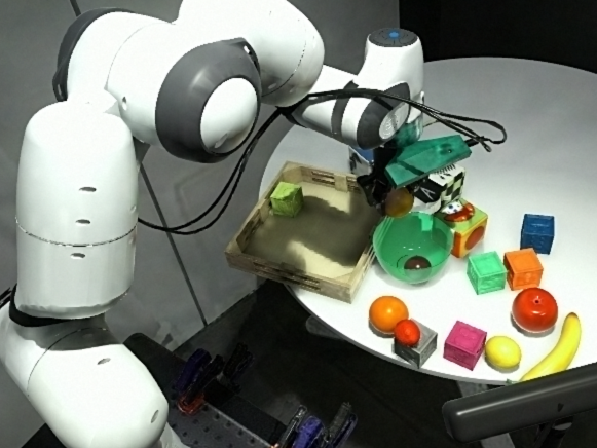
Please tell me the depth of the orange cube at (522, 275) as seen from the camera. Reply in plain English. The orange cube at (522, 275) lies at roughly 1.17 metres from the camera.
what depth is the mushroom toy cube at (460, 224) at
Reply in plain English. Seen from the camera, the mushroom toy cube at (460, 224) lies at a depth of 1.22 metres.
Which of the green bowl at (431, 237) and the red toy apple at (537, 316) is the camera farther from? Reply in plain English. Of the green bowl at (431, 237) and the red toy apple at (537, 316), the more distant from the viewpoint is the green bowl.
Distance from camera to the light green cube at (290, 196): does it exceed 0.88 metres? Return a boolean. true
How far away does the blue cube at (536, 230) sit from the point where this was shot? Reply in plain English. The blue cube at (536, 230) is at a depth of 1.22 metres.
